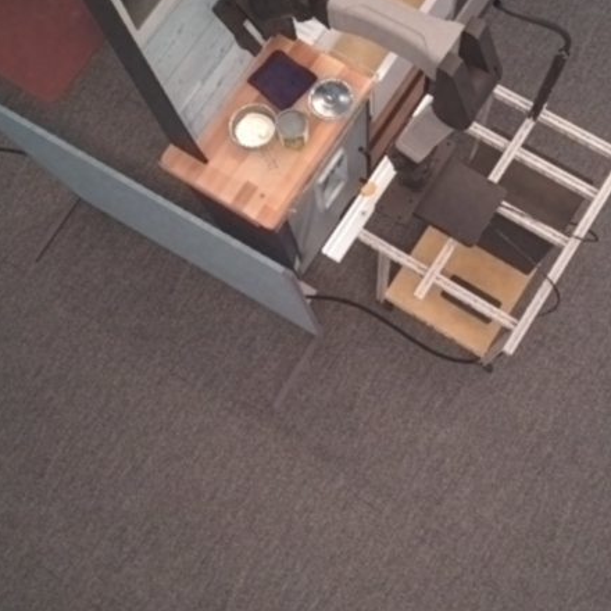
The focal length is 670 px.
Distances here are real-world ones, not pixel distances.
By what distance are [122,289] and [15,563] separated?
30.43 inches

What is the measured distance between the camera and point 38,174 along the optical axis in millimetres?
2013

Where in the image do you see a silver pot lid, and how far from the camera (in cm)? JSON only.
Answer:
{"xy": [332, 97], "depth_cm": 139.0}

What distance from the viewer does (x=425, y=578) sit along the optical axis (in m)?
1.659

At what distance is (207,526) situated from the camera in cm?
173.7

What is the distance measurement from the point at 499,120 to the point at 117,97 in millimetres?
1131

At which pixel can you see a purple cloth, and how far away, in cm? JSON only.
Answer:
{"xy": [275, 81], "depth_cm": 141.5}

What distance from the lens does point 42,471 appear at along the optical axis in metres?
1.809

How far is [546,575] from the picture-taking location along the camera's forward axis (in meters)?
1.635

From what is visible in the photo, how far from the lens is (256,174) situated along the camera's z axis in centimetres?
138.1

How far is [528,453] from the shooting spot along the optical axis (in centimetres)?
170.6

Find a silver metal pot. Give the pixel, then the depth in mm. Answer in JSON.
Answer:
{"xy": [258, 129], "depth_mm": 1402}

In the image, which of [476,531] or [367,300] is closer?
[476,531]

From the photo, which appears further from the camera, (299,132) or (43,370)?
(43,370)

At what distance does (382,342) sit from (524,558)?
0.653 meters

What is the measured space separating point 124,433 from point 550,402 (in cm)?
113.6

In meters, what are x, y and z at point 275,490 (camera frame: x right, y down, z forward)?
(-0.078, 0.484, 1.742)

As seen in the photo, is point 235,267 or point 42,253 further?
point 42,253

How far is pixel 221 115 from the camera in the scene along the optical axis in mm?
1418

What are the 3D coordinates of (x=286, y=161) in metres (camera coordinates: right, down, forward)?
(-0.038, -0.294, 1.381)
